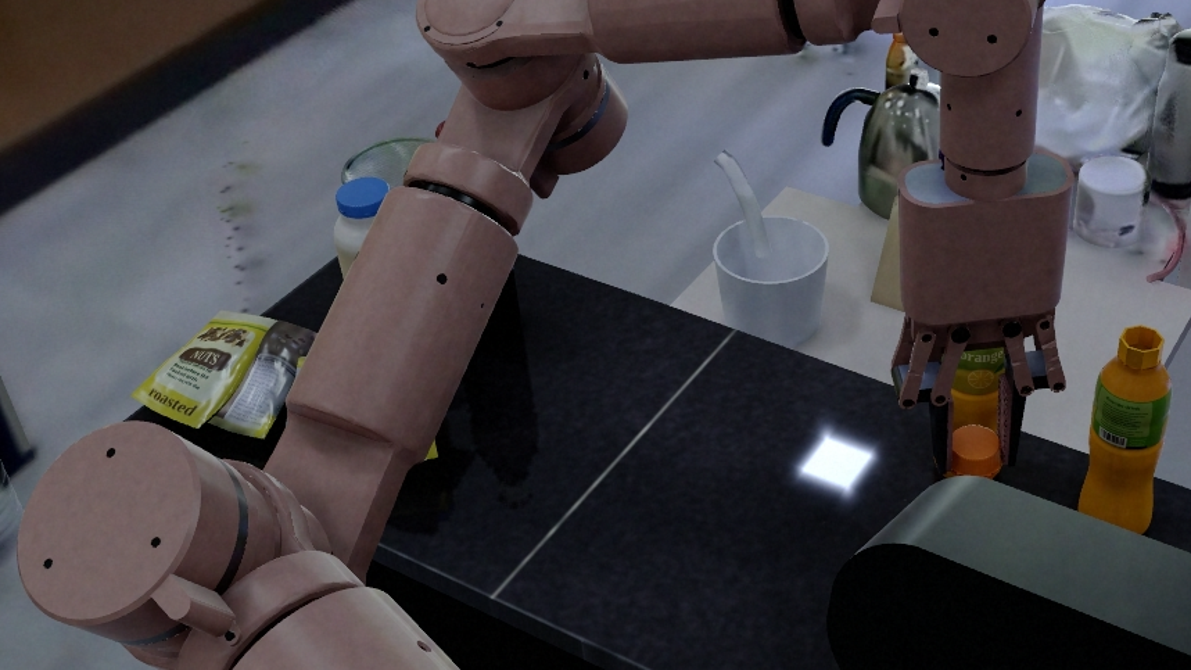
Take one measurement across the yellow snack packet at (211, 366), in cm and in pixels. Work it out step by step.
Real size ≈ 10.9 cm
Edges: (162, 414), (263, 317)
Apparent size = √((263 − 162)² + (414 − 317)²) = 140 px
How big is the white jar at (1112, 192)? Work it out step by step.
Real size ≈ 12.1 cm
Edges: (1105, 246), (1118, 156)
Apparent size = √((1118 − 1105)² + (246 − 156)²) = 91 px
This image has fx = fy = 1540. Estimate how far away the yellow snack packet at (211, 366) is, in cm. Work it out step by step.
Depth = focal length × real size ÷ apparent size = 1540 × 10.9 ÷ 140 = 119.9 cm
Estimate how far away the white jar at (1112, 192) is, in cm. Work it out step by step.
Depth = focal length × real size ÷ apparent size = 1540 × 12.1 ÷ 91 = 204.8 cm
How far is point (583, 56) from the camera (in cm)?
80.3
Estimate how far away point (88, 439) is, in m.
0.64
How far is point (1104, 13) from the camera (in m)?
2.12
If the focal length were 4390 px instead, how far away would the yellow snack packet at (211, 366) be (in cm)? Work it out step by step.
Depth = focal length × real size ÷ apparent size = 4390 × 10.9 ÷ 140 = 341.8 cm
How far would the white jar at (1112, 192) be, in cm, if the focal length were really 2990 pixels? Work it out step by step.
Depth = focal length × real size ÷ apparent size = 2990 × 12.1 ÷ 91 = 397.6 cm
